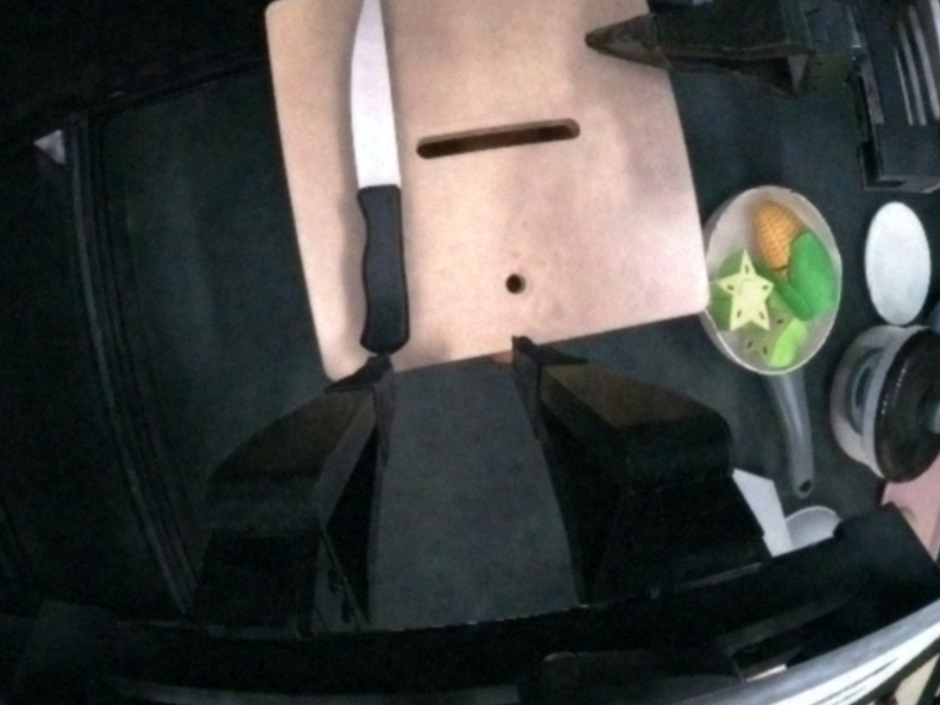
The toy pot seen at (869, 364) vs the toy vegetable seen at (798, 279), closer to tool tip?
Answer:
The toy vegetable
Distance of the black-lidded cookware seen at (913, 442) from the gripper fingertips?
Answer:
34.4 cm
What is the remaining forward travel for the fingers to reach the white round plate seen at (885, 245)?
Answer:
14.3 cm
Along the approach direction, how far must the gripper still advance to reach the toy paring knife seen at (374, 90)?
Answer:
5.6 cm
